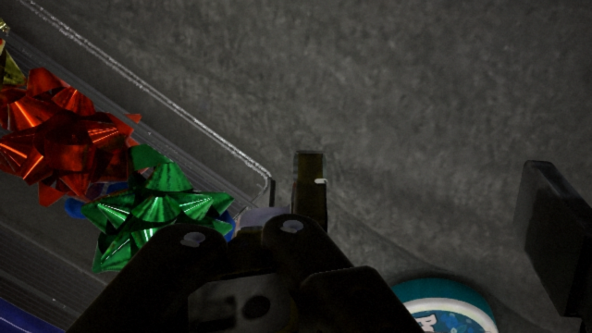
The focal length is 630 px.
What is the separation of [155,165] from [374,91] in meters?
0.105

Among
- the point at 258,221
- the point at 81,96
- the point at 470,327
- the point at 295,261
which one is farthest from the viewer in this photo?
the point at 470,327

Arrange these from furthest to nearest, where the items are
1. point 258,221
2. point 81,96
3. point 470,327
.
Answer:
point 470,327 > point 81,96 > point 258,221

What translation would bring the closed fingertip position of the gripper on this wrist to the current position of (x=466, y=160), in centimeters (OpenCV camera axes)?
(5.1, -0.8, 14.0)

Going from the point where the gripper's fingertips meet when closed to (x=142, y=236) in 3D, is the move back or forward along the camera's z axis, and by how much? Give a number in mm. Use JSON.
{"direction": "forward", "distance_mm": 98}

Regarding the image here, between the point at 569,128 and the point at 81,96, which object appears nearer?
the point at 81,96

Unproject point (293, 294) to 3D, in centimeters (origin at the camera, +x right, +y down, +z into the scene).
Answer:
(0.0, 2.2, 10.7)

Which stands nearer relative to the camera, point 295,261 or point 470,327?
point 295,261

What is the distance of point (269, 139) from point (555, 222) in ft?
0.591

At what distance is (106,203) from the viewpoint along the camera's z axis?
0.271m

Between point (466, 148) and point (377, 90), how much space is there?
5.4 centimetres

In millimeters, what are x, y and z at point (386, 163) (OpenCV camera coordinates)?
(45, -2, 314)

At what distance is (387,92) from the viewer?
29.5cm

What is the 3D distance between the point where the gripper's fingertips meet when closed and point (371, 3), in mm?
122

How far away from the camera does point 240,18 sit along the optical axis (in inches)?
10.91

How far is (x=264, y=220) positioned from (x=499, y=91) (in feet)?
0.637

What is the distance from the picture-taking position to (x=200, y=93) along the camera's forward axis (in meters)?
0.297

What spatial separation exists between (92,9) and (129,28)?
17 mm

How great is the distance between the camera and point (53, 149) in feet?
0.885

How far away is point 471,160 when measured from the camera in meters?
0.311

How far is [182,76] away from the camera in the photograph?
11.48 inches

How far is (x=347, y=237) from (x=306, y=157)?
188 mm

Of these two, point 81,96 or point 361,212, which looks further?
point 361,212

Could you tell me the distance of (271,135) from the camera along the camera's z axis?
1.006 ft

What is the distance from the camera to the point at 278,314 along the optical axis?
12.2 centimetres

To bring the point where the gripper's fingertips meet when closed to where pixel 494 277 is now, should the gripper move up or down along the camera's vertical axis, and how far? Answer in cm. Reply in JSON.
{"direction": "down", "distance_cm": 5.6}

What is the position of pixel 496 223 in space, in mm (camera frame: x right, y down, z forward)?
(105, 30, 331)
